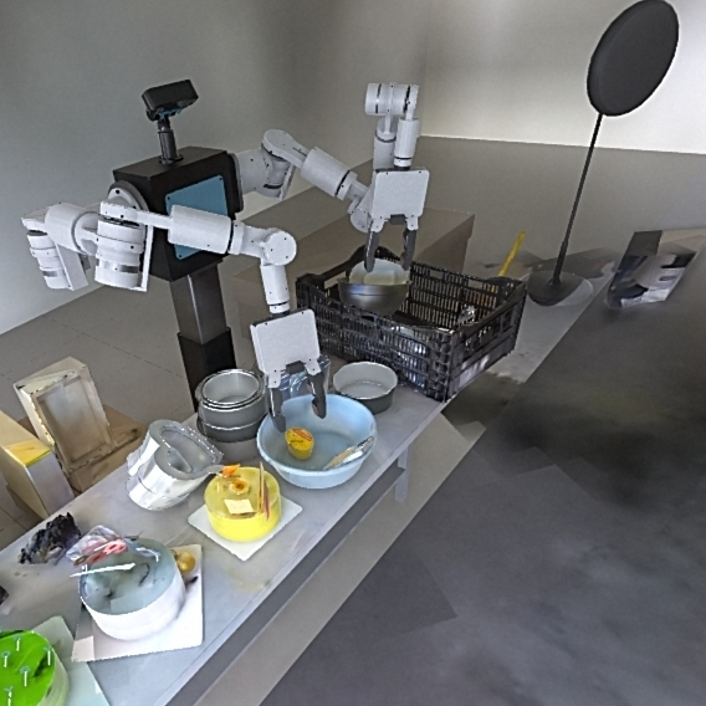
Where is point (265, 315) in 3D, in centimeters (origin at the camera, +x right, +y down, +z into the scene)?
(-52.8, -19.6, 317.9)

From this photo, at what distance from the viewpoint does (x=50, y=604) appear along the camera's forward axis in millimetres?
1004

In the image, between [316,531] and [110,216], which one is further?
[316,531]

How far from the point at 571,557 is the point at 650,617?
0.293 meters

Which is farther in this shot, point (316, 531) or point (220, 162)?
point (220, 162)

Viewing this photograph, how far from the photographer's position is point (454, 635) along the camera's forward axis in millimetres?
1678

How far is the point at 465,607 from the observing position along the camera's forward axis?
1775 mm

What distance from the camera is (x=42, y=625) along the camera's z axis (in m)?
0.956

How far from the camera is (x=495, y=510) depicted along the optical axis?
7.118 feet

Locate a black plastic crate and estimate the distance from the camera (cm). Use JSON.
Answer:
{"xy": [440, 383], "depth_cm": 162.7}

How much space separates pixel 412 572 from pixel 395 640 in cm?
28.7

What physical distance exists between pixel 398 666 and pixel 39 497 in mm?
1377

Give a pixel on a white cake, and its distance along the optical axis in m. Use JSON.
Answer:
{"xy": [155, 600], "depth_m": 0.921}

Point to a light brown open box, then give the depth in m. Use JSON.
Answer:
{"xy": [76, 423], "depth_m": 1.809}

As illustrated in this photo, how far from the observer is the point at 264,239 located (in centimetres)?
118.7

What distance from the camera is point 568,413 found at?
2.725 meters

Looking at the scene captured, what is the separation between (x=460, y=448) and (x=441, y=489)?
0.944 feet

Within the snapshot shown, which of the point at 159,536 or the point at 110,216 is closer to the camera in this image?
the point at 110,216

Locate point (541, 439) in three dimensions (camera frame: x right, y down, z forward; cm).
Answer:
(83.0, 41.8, 255.5)

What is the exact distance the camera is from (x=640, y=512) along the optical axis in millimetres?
2180
